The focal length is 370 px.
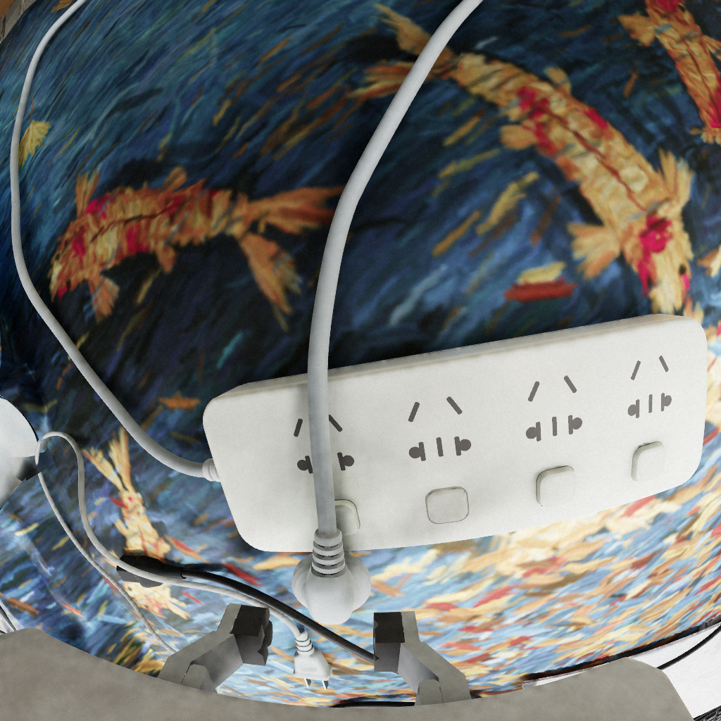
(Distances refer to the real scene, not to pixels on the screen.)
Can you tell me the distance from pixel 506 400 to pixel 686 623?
26.6 centimetres

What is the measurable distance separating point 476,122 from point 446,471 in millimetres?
141

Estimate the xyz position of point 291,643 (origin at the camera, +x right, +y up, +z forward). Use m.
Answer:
(-0.045, -0.185, 0.192)

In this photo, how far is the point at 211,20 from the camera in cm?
13.5

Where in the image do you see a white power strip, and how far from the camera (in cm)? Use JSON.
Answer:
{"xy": [605, 441], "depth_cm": 11.5}

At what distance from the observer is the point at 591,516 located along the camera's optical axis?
5.84 inches

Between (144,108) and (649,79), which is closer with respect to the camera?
(649,79)

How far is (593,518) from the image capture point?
148mm

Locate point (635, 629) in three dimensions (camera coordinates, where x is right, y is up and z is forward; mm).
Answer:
(186, -181, 154)

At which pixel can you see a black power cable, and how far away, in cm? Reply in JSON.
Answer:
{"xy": [360, 651], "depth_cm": 16.2}

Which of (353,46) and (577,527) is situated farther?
(577,527)

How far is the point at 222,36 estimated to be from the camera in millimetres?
136

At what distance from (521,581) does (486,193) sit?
0.189m

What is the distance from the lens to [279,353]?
15.8 centimetres

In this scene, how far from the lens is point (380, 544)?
0.444ft

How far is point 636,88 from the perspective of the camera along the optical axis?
0.359ft

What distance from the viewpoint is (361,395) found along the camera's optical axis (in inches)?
4.97

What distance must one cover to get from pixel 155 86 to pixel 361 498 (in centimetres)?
23.5
